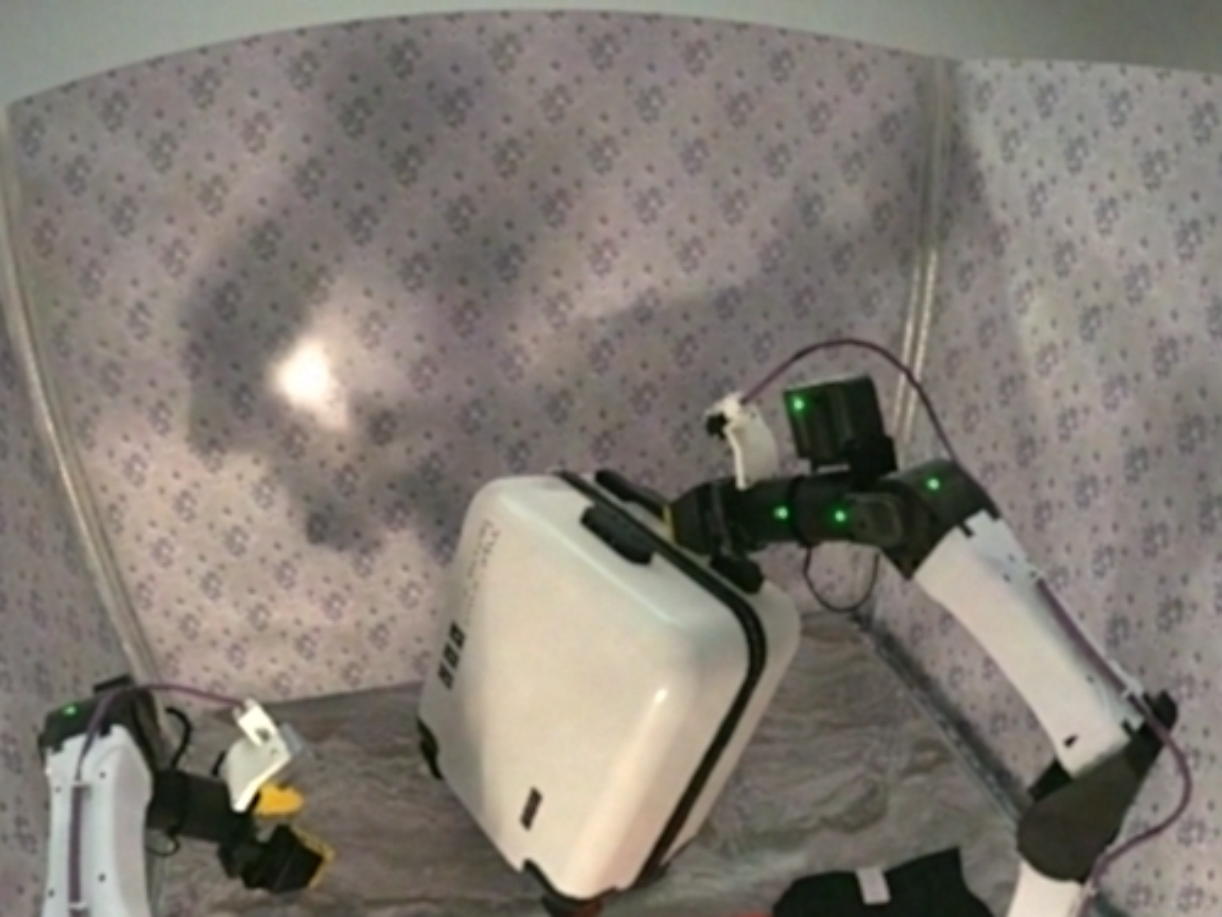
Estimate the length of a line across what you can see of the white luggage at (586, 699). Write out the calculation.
True span ~ 32.8 cm
Edges: (440, 619), (727, 777)
Span in pixels = sqrt((727 - 440)**2 + (777 - 619)**2) = 328 px
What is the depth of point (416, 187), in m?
0.733
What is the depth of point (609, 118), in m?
0.744
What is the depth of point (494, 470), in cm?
95.1
